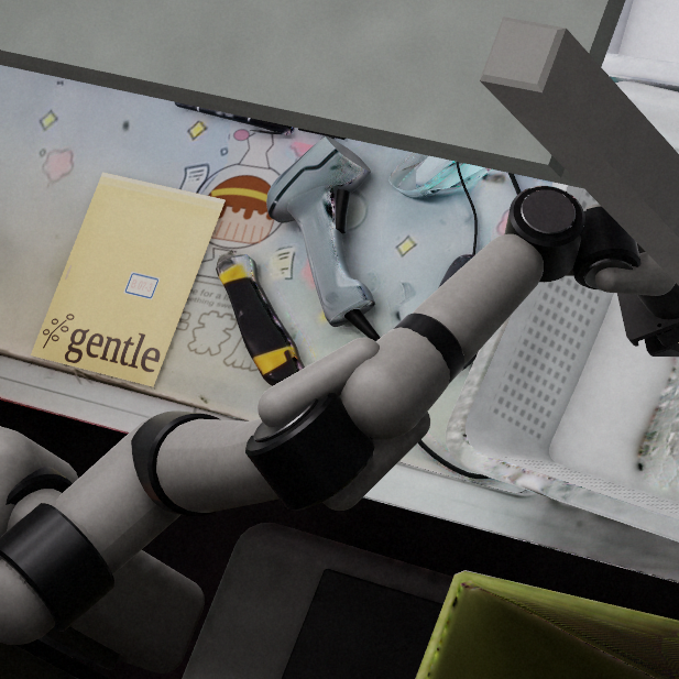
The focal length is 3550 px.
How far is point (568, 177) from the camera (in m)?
2.09
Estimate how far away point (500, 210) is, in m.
3.34
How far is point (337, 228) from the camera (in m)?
3.37
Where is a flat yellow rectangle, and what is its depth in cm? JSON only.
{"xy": [123, 271], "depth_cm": 346.8}
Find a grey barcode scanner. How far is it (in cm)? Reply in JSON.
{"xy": [313, 175], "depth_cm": 336.1}
